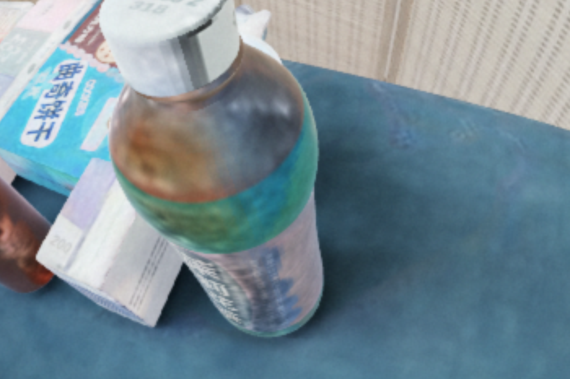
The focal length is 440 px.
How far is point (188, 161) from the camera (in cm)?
10.2
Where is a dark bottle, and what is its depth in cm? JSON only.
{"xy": [7, 226], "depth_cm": 21.2}
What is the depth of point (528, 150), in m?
0.291
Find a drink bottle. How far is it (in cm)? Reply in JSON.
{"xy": [227, 218], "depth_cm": 10.9}
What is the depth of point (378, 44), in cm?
98.5
